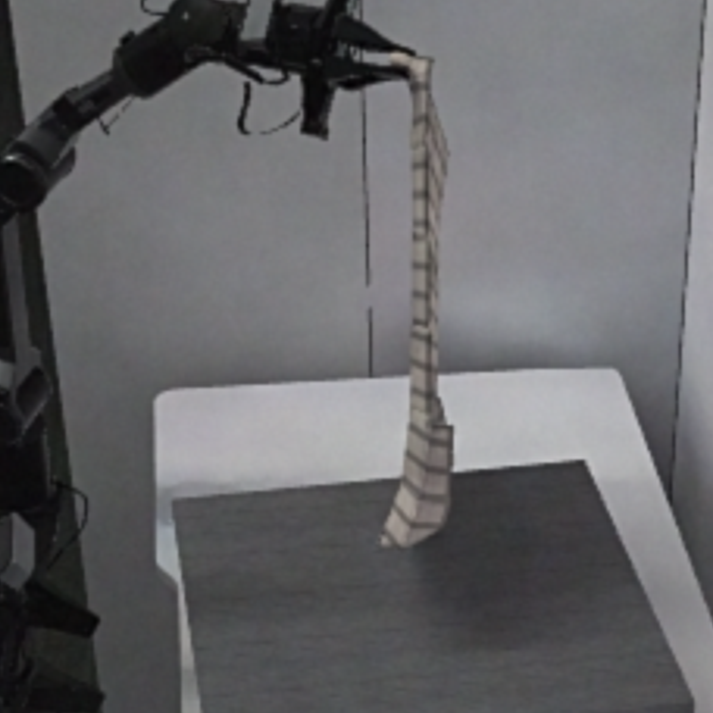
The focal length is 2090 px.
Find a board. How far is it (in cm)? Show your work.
Pixel: (573, 652)
Edge pixels: (194, 663), (649, 606)
Size in pixels = √((649 - 194)² + (663 - 606)²) = 459 px
Actual size ≈ 46.1 cm
Distance = focal length × actual size / size in pixels = 2090 × 46.1 / 459 = 209.9 cm
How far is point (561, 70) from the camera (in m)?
2.489
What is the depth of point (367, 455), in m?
2.546
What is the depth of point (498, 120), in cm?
252.3
